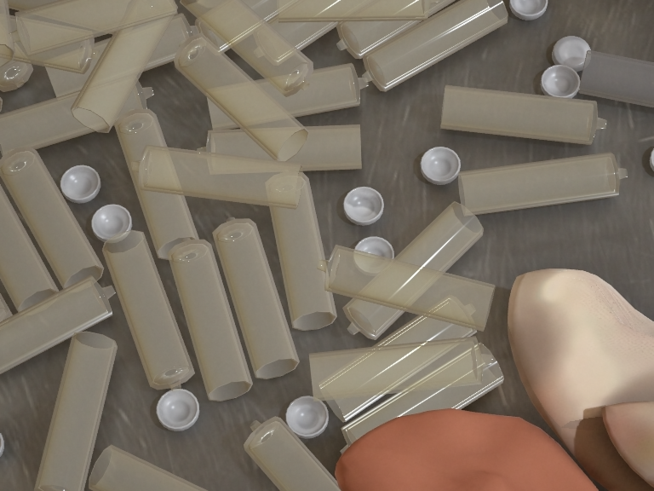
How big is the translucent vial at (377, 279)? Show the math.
Physical size ≈ 5.4 cm
Edge pixels: (317, 264), (490, 308)
Size in the image = √((490 − 317)² + (308 − 264)²) = 179 px
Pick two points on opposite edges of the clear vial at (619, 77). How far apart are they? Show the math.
Physical size ≈ 1.4 cm
Edge pixels: (615, 100), (624, 57)
Size in the image = √((624 − 615)² + (100 − 57)²) = 44 px
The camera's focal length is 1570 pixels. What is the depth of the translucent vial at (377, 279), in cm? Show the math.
Depth = focal length × physical size / size in the image = 1570 × 5.4 / 179 = 47.4 cm
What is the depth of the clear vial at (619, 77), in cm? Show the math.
Depth = focal length × physical size / size in the image = 1570 × 1.4 / 44 = 50.0 cm
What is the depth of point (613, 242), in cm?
49.8
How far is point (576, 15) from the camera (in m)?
0.535
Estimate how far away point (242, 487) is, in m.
0.467
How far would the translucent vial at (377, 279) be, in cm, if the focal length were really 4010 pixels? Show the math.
Depth = focal length × physical size / size in the image = 4010 × 5.4 / 179 = 121.0 cm
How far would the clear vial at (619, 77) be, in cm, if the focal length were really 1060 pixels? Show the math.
Depth = focal length × physical size / size in the image = 1060 × 1.4 / 44 = 33.7 cm
